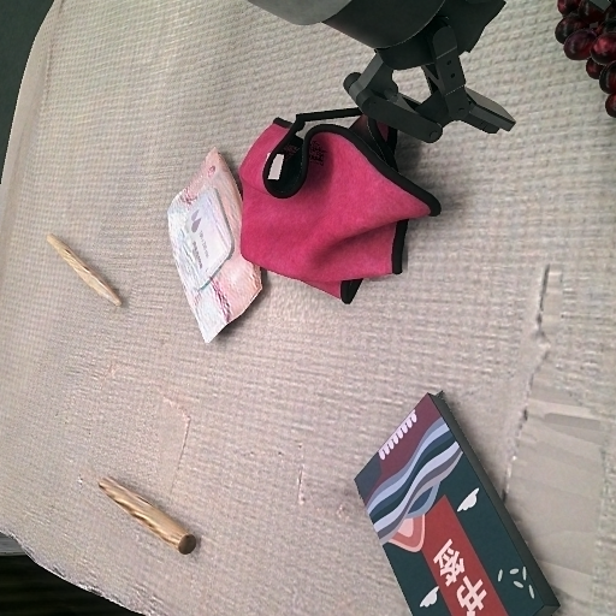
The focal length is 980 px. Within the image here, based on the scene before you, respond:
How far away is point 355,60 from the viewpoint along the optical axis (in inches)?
32.04

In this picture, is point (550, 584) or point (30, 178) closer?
point (550, 584)

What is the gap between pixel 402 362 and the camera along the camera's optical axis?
710 mm

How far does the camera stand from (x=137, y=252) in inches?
41.64

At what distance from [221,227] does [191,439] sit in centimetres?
19.8

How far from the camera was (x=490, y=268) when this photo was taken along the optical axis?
66.0 centimetres

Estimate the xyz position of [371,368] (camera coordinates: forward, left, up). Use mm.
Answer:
(735, -47, -45)

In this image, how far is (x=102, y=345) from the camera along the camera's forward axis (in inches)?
42.69

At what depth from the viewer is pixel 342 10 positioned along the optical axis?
44.3 cm

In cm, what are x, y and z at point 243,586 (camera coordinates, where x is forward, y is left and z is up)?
(80.9, 5.3, -22.9)

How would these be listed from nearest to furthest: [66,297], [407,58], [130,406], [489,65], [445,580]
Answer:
[407,58]
[445,580]
[489,65]
[130,406]
[66,297]

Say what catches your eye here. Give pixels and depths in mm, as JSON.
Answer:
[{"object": "tapered wooden stick", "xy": [54, 242], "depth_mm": 1199}]

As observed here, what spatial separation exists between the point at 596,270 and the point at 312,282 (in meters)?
0.257

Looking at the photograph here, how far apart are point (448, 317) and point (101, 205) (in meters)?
0.590

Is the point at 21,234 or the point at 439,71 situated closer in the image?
the point at 439,71

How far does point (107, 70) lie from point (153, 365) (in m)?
0.414

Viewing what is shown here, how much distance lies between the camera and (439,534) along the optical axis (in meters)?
0.632

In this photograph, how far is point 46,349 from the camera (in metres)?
1.199
